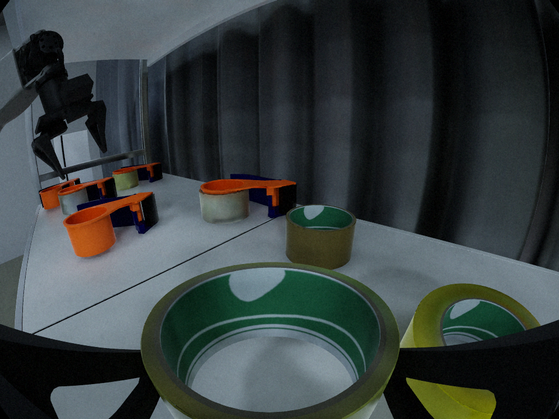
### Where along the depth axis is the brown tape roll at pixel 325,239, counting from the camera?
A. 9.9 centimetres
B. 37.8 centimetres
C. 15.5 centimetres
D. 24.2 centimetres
D. 24.2 centimetres

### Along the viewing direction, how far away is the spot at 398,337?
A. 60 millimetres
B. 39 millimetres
A. 60 millimetres

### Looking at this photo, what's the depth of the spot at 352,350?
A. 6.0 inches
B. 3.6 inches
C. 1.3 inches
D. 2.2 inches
B. 3.6 inches

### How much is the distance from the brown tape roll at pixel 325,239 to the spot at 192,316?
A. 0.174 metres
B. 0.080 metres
A. 0.174 metres

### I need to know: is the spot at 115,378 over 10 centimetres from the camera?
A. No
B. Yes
A. No

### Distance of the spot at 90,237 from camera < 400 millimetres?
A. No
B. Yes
B. Yes

